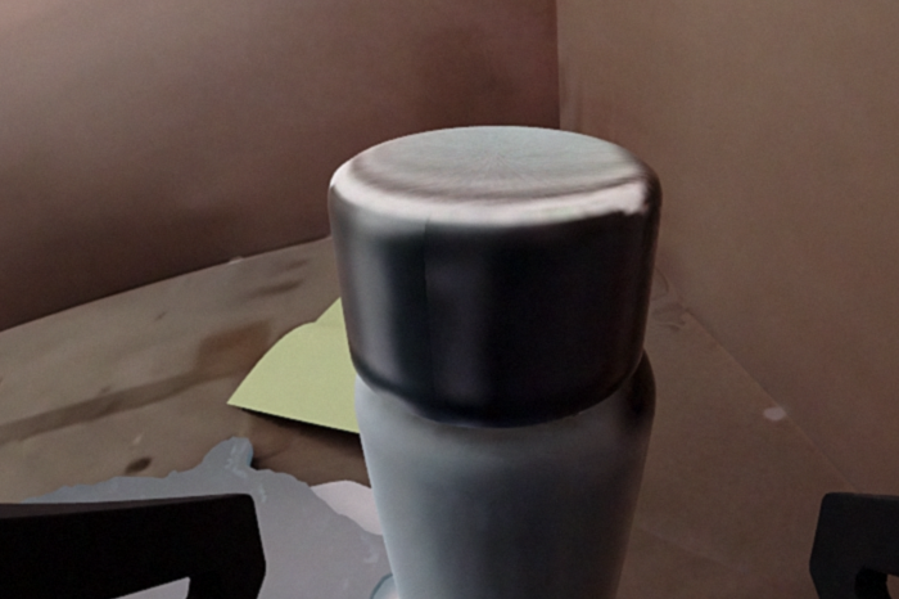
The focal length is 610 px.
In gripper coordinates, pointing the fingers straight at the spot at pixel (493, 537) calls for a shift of 8 mm to the left and 11 mm down.
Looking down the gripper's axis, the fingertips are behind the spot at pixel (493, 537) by 21 mm.
